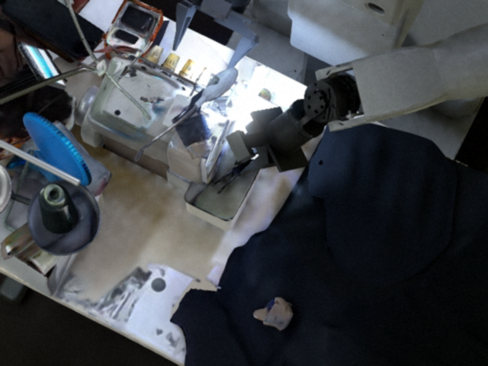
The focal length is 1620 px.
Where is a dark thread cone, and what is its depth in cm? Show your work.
Pixel: (54, 196)
Endpoints: (42, 216), (72, 201)
Apparent span = sqrt((72 - 42)**2 + (216 - 201)**2) = 34 px
Real span ~ 4.9 cm
Distance = focal length * real span / apparent span = 1620 * 4.9 / 34 = 233.5 cm
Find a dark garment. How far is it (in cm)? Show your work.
Pixel: (366, 185)
Endpoints: (371, 282), (387, 127)
Apparent span = sqrt((387 - 371)**2 + (282 - 127)**2) = 156 px
Real span ~ 25.8 cm
Distance = focal length * real span / apparent span = 1620 * 25.8 / 156 = 267.9 cm
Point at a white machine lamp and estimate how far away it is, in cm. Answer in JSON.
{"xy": [210, 91], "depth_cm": 239.0}
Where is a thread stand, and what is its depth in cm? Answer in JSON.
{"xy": [55, 247], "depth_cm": 230.8}
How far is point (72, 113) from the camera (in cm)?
253.2
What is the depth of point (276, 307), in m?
2.506
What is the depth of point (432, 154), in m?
2.591
